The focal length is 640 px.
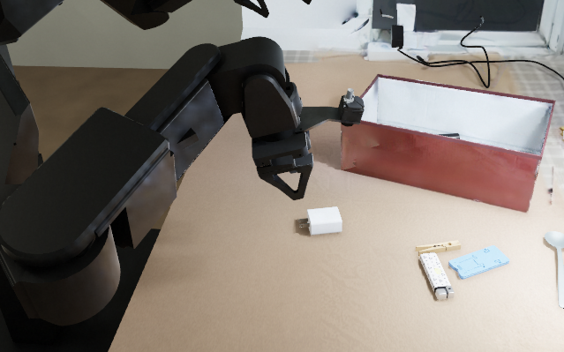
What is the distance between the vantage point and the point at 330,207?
3.212 feet

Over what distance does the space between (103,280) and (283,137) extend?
0.28m

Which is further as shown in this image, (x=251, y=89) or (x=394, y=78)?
(x=394, y=78)

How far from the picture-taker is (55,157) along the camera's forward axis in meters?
0.57

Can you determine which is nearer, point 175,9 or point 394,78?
point 394,78

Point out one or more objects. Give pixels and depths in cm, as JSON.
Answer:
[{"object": "wooden clothes peg", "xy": [448, 245], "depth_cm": 92.2}, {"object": "blue rectangular block", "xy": [481, 262], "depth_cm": 89.5}, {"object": "white patterned lighter", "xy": [433, 275], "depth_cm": 86.8}, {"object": "white charger plug", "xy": [324, 217], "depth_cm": 95.9}]

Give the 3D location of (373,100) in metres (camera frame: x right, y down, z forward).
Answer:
(0.170, -0.140, 1.191)

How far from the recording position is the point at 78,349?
1.24m

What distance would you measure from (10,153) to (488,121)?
0.83 m

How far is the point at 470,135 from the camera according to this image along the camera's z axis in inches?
46.10

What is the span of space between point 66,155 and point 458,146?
61.8cm

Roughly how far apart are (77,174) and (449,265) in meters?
0.55

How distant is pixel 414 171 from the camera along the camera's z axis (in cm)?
104.3

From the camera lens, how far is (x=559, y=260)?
0.89 meters

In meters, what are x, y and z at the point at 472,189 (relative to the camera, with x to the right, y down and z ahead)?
(0.299, 0.021, 1.011)

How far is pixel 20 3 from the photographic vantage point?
33.43 inches

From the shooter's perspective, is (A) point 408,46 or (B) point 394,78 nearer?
(B) point 394,78

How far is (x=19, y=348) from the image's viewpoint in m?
1.25
